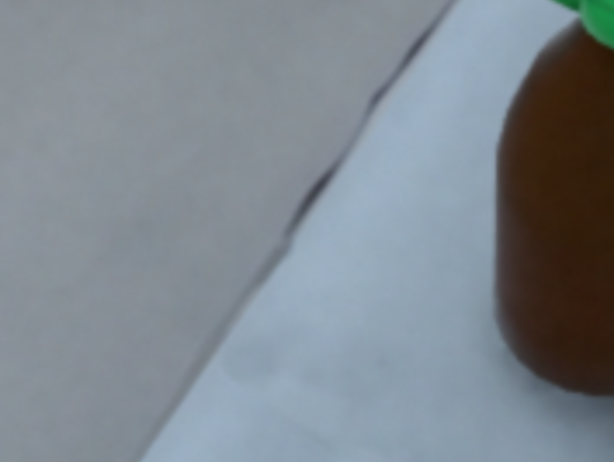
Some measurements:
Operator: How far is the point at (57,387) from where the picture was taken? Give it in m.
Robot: approximately 0.30 m
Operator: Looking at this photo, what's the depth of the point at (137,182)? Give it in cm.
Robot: approximately 35 cm
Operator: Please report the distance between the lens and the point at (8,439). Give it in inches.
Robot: approximately 12 in
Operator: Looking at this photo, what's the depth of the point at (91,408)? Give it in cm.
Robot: approximately 30 cm
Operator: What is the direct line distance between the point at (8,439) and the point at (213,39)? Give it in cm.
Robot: approximately 17 cm
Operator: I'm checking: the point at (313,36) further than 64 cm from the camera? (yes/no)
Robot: no
